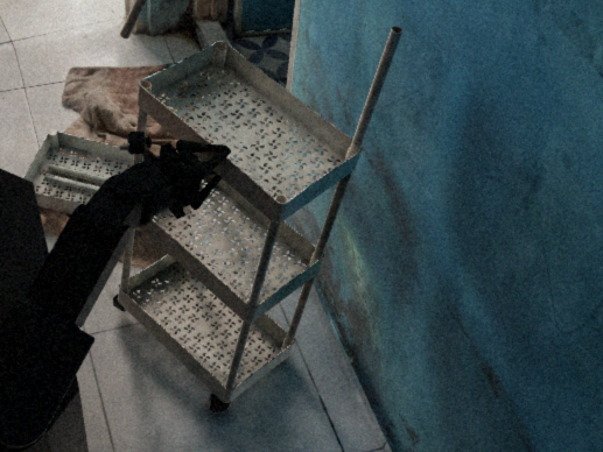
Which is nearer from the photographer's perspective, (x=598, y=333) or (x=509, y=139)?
(x=598, y=333)

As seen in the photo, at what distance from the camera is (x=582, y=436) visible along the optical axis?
1.105 meters

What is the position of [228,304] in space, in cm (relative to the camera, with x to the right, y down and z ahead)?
(-12.3, 13.2, 153.1)

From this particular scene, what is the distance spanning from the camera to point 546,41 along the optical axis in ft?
3.321

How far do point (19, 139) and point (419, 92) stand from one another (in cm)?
119.2

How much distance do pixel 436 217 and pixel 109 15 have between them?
1.499 m

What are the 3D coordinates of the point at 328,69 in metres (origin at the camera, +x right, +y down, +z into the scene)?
(0.048, -0.284, 1.652)

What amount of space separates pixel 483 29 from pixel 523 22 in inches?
3.47

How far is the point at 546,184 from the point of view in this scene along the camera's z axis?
1070mm

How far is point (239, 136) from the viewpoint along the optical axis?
4.698ft

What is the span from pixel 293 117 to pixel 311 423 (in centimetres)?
60.4

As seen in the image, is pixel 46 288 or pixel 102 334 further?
pixel 102 334

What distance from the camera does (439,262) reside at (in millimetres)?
1376

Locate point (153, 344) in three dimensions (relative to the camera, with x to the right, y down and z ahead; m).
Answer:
(-0.295, 0.236, 1.814)

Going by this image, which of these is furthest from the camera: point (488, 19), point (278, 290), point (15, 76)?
point (15, 76)

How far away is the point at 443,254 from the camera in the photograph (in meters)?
1.356

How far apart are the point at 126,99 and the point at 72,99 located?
133 mm

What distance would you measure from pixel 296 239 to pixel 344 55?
0.334 m

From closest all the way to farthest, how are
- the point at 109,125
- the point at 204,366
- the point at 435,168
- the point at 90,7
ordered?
the point at 435,168 < the point at 204,366 < the point at 109,125 < the point at 90,7

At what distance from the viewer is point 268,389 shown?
5.816ft

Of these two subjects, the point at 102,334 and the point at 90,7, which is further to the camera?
the point at 90,7

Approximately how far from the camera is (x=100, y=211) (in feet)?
3.984

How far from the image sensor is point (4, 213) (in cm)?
168.4
